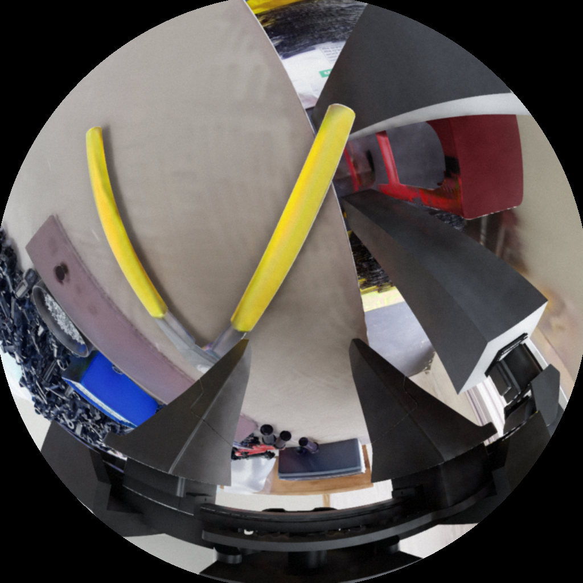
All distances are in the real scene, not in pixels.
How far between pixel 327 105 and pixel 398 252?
403 millimetres

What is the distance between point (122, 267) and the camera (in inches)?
3.05

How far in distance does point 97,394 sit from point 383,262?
0.607m

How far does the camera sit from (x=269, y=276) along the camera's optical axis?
0.082m

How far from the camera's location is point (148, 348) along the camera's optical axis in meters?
0.123

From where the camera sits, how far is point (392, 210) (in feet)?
1.576

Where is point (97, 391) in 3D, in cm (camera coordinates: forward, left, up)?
(11.8, 18.8, -9.7)

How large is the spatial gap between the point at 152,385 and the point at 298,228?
0.531ft

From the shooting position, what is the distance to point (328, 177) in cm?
6.2

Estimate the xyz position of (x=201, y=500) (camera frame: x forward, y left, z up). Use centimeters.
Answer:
(3.7, 2.9, -6.8)

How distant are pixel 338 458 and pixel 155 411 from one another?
0.920 ft

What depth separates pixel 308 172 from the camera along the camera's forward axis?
0.060m

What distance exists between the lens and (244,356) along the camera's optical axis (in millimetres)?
87

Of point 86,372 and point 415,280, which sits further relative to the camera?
point 415,280

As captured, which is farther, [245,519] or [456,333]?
[456,333]

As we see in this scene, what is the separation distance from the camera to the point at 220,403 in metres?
0.061

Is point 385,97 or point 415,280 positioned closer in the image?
point 385,97
